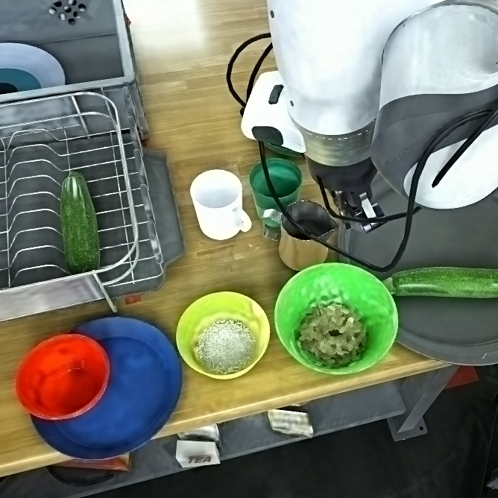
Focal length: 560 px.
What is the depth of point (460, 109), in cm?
32.7
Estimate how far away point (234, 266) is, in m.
0.82
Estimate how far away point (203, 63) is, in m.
1.04
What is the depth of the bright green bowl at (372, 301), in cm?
72.4
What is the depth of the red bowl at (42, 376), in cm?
65.7
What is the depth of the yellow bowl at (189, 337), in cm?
72.6
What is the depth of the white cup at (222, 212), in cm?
82.4
